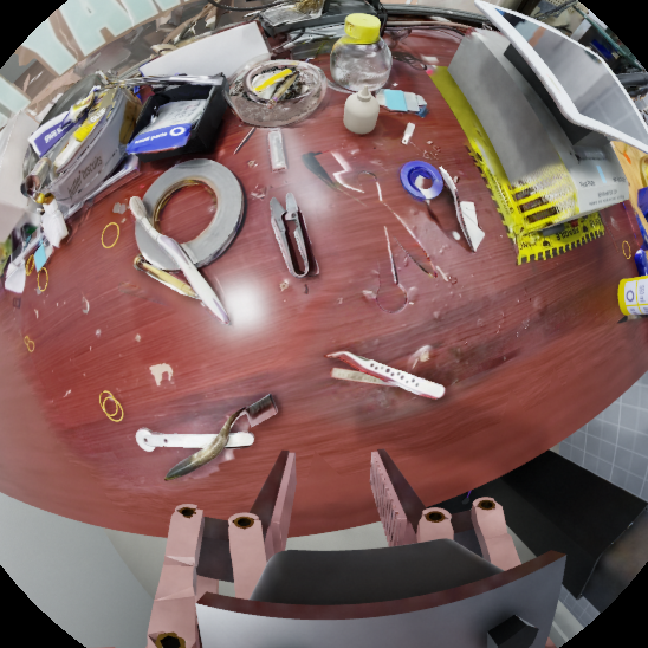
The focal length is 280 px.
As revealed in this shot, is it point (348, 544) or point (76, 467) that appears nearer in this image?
point (76, 467)

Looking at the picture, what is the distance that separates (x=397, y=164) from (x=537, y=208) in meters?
0.18

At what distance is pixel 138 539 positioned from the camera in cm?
101.6

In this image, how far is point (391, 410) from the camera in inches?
10.90

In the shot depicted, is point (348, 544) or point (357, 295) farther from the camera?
point (348, 544)

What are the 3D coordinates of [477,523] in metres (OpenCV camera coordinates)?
(0.045, 0.059, 0.059)

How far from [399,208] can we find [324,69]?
0.24 m

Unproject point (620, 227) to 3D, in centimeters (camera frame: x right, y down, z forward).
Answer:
(54.0, -17.0, 28.1)

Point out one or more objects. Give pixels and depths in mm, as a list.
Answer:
- clear bottle (371, 62): 222 mm
- cardboard box (24, 219): 223 mm
- white tablet (563, 111): 109 mm

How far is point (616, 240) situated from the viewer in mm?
280

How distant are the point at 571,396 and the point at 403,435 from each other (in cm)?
26.6

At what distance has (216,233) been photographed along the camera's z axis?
0.27 m

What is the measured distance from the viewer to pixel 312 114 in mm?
277

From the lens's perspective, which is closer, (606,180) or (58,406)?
(606,180)

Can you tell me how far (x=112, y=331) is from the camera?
275mm

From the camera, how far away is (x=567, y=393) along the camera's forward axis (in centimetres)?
27.9

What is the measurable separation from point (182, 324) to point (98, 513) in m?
0.37

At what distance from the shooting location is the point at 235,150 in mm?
276
